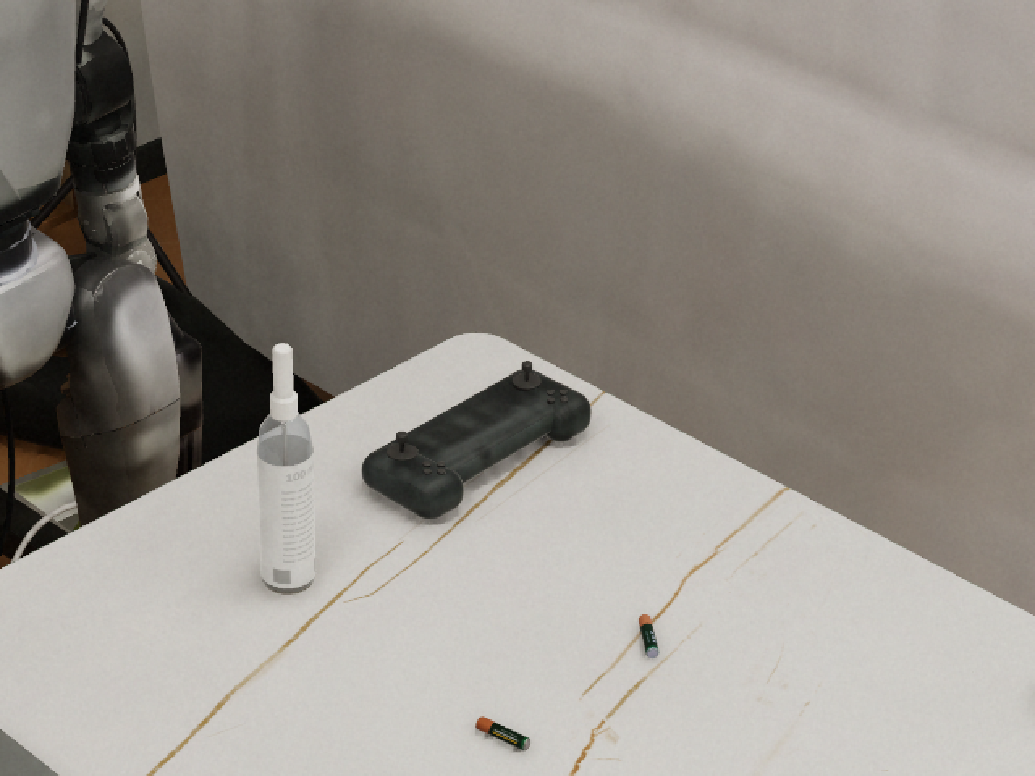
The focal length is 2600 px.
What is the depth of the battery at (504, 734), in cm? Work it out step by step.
Physical size ≈ 4.5 cm
Endpoints: (477, 721), (530, 746)
Size in the image = √((530 - 477)² + (746 - 721)²) = 59 px
Distance from the camera = focal length · physical size / size in the image = 2600 · 4.5 / 59 = 198.3 cm
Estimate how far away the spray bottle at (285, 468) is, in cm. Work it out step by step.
Physical size ≈ 4.4 cm
Endpoints: (257, 469), (313, 468)
Size in the image = √((313 - 257)² + (469 - 468)²) = 56 px
Distance from the camera = focal length · physical size / size in the image = 2600 · 4.4 / 56 = 204.3 cm
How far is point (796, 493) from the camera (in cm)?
220.3
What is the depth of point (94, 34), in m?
2.20
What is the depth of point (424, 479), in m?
2.14
